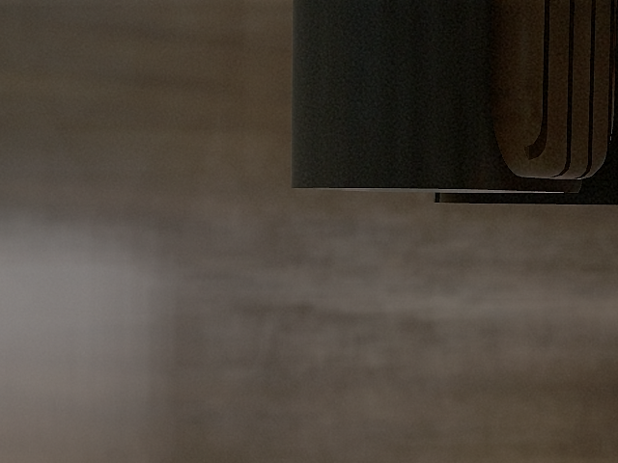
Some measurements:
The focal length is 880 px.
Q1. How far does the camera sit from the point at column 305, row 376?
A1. Approx. 4.8 inches

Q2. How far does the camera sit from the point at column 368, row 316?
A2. Approx. 4.8 inches

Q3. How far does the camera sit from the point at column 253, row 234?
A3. Approx. 4.7 inches

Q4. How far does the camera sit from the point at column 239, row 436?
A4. Approx. 4.7 inches

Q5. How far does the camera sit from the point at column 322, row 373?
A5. Approx. 4.8 inches

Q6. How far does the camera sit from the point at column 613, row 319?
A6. Approx. 5.1 inches

